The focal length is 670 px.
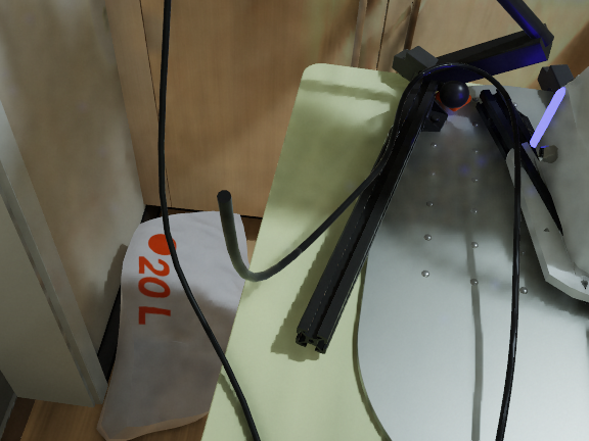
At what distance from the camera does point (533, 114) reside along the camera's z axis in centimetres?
70.3

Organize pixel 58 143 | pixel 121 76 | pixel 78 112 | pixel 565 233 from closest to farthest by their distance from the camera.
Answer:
pixel 565 233
pixel 58 143
pixel 78 112
pixel 121 76

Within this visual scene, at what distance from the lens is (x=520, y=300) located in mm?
553

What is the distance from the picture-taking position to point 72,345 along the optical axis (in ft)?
3.765

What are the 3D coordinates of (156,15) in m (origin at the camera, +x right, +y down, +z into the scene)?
(-0.234, -0.349, 1.128)

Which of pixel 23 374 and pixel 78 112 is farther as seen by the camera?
pixel 23 374

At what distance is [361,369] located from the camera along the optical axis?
50.6cm

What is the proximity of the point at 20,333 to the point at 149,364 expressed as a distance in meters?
0.225

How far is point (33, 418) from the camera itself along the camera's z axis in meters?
1.311

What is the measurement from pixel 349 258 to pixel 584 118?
8.59 inches

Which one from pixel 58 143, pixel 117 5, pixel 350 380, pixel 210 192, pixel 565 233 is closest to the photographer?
pixel 350 380

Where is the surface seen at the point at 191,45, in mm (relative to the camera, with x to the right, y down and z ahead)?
(-181, -308, 1168)

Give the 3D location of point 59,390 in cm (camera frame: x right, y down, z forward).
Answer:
(-45.8, 33.2, 128.5)

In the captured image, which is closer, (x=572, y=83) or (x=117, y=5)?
(x=572, y=83)

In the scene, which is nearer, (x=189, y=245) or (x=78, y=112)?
(x=78, y=112)

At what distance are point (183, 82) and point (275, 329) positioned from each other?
0.805 meters

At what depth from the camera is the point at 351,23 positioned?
43.46 inches

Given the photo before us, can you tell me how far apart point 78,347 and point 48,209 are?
0.971 feet

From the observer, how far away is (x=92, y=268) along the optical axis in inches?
47.62

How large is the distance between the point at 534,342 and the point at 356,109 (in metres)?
0.303

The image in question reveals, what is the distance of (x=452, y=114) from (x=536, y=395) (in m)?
0.311

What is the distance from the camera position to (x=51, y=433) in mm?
1294

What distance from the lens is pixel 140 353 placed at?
1.130m
